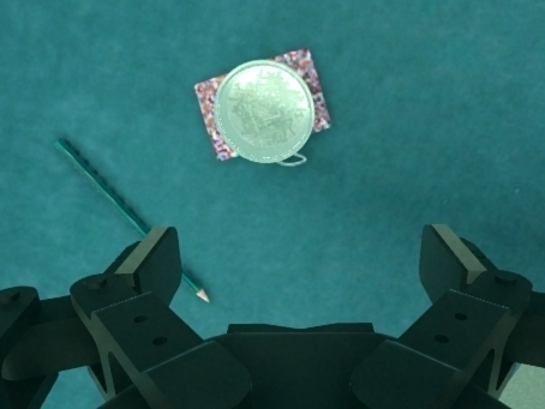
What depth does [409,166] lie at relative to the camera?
0.315 metres

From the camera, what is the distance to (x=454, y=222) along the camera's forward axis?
32.8 centimetres

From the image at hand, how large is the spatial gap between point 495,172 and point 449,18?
114 mm

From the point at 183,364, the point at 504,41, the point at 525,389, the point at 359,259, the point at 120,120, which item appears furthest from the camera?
the point at 525,389

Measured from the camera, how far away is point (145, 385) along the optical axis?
0.067m

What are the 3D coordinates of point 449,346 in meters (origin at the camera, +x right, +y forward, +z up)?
(0.031, 0.071, -0.024)

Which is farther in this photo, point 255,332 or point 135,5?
point 135,5

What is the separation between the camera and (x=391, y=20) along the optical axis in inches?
11.19

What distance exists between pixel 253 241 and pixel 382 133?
0.129 m

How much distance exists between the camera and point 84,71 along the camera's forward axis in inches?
12.19

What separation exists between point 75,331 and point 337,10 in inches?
10.07

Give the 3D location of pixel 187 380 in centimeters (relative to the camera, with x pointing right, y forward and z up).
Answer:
(-1.2, 6.3, -2.6)

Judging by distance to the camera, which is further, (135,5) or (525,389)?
(525,389)

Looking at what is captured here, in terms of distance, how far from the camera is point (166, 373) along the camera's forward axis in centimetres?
6.5

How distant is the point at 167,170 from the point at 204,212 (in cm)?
4.2

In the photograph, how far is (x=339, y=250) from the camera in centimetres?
34.2

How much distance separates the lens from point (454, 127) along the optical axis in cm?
30.4
